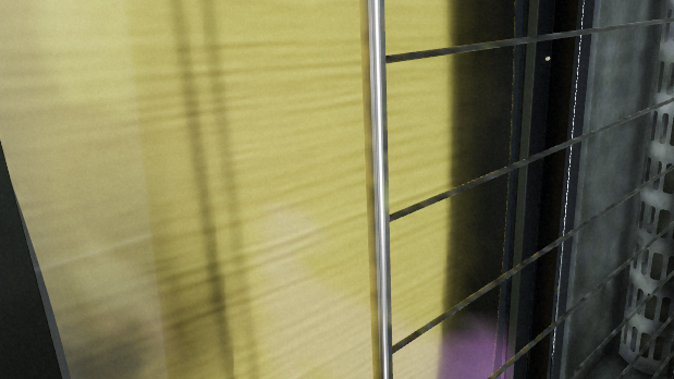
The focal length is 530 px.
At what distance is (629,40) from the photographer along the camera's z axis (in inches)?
8.68

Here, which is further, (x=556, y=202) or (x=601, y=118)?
(x=601, y=118)

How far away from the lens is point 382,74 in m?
0.076

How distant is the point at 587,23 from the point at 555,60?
1.5 centimetres

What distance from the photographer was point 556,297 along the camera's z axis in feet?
0.648

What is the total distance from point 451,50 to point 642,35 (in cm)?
18.9

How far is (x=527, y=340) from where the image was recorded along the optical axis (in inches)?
8.14

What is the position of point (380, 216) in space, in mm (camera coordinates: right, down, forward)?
(7, 4, 83)

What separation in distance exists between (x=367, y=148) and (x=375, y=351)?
0.036m

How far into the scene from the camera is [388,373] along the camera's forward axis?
0.303 ft

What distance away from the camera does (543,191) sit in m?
0.188

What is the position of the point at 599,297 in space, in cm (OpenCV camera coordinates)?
(12.9, 5.3, 25.8)

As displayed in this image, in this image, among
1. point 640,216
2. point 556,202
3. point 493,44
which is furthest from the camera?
point 640,216

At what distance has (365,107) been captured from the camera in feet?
0.257

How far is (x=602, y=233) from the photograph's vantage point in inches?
9.57

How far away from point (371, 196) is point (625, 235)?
233 mm

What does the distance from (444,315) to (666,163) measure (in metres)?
0.190

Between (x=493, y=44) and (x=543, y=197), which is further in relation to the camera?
(x=543, y=197)

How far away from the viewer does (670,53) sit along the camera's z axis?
228mm

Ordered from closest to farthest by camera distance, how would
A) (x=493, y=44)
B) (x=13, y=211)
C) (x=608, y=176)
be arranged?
(x=13, y=211) → (x=493, y=44) → (x=608, y=176)

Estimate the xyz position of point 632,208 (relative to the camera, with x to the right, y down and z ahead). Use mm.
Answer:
(149, 10, 264)

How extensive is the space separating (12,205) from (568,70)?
0.529ft

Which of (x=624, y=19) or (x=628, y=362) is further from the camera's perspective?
(x=628, y=362)
